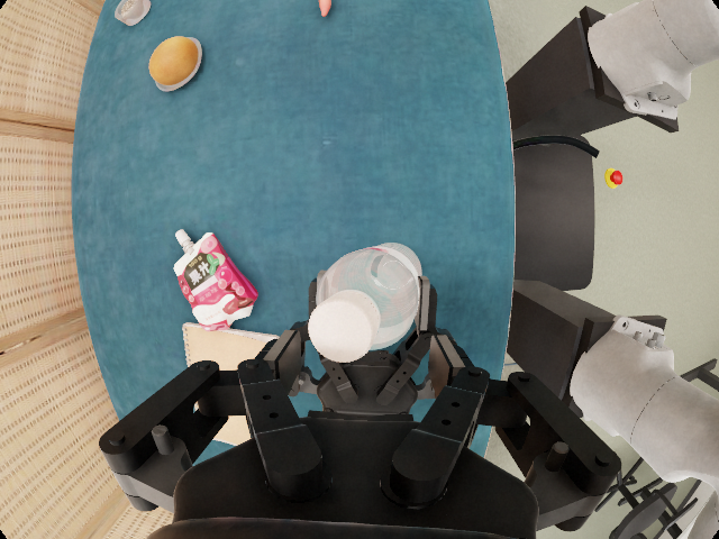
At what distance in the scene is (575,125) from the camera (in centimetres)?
46.2

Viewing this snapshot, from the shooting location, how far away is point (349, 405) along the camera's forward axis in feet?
0.769

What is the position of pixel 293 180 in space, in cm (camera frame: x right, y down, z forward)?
(-7.8, -10.6, 34.9)

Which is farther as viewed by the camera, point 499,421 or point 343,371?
point 343,371

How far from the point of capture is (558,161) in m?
0.840

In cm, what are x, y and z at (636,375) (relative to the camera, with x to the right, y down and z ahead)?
(35.2, 13.5, 25.8)

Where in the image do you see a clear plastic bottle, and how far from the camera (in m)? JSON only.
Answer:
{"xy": [388, 263], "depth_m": 0.187}

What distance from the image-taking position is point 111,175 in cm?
35.4

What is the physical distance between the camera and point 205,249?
355 mm

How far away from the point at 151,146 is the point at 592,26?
27.21 inches

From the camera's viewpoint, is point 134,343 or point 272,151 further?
point 134,343

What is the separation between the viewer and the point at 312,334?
0.143 m

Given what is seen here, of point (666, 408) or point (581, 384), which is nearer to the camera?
point (666, 408)

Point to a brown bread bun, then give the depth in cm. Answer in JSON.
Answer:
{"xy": [173, 63], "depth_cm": 28.4}

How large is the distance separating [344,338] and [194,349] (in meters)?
0.346

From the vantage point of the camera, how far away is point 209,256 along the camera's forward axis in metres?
0.351

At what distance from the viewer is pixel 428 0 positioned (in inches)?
11.64

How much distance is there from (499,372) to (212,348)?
1.317 feet

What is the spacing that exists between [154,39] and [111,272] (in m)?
0.387
